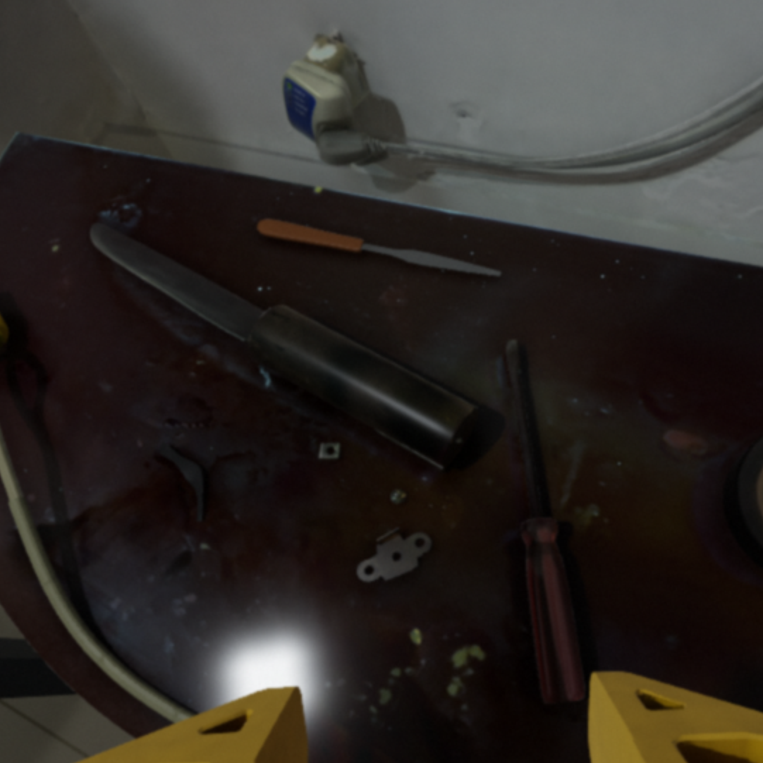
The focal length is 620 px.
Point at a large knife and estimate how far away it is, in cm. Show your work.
Location: (268, 342)
Edges: (261, 365), (292, 309)
Apparent span = √((292 - 261)² + (365 - 309)²) = 64 px
Real span ≈ 3.0 cm
Distance from the camera = focal length · real span / apparent span = 620 · 3.0 / 64 = 29.1 cm
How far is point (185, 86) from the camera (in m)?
0.674
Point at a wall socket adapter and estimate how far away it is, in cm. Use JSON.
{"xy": [313, 93], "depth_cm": 48.7}
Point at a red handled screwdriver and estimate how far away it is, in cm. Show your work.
Location: (540, 543)
Edges: (508, 341), (564, 702)
Apparent span = √((564 - 508)² + (702 - 341)²) = 365 px
Real span ≈ 15.3 cm
Distance from the camera = focal length · real span / apparent span = 620 · 15.3 / 365 = 26.0 cm
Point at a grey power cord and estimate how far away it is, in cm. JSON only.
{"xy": [344, 151], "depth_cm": 52.2}
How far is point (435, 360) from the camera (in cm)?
29.9
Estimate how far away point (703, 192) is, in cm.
49.2
